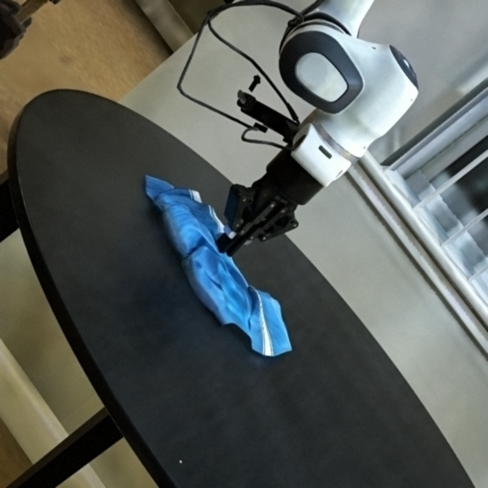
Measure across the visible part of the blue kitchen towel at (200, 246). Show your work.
Actual size ≈ 30.6 cm
Opposite edges: (152, 177), (276, 355)
Size in pixels = √((276 - 152)² + (355 - 177)²) = 217 px
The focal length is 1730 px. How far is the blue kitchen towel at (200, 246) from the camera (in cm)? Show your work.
Distance from the camera = focal length · actual size / size in pixels = 1730 · 30.6 / 217 = 244.0 cm
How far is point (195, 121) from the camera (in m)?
3.201
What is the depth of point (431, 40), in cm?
305.9
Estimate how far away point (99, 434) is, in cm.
283.2
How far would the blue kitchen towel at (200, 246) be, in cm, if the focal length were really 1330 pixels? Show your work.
Distance from the camera = focal length · actual size / size in pixels = 1330 · 30.6 / 217 = 187.5 cm
